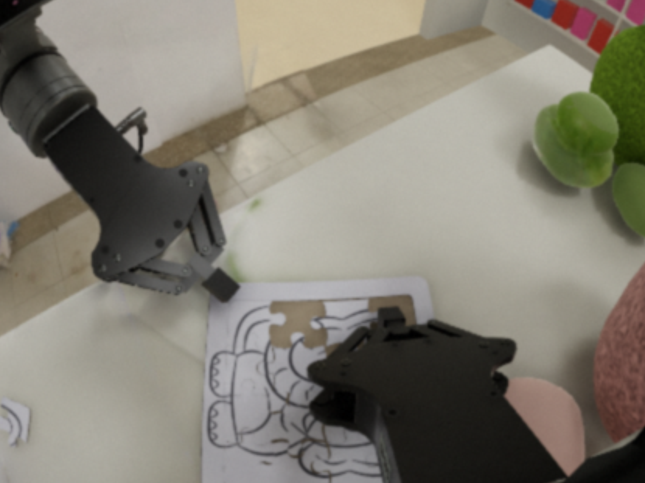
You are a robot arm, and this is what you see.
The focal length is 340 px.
Which way is the green toy at pixel (644, 109) from the fingertips, left or right, and how far? Use millimeters. Answer: 253 mm right.
quick check: point (631, 52) left or right of the tool tip Answer: Right.
how much to nudge the hand left or right for point (627, 211)
Use millimeters. Answer: 242 mm right.
Along the gripper's pointing direction, how far is the fingertip plane from point (627, 211)? Use millimeters. Answer: 30 mm.
gripper cam: up or down to line up with the green toy at pixel (644, 109)? Answer: Up.
How far is the green toy at pixel (644, 109) beyond where the jaws currently end, along the gripper axis? Use millimeters. Answer: 16 mm.
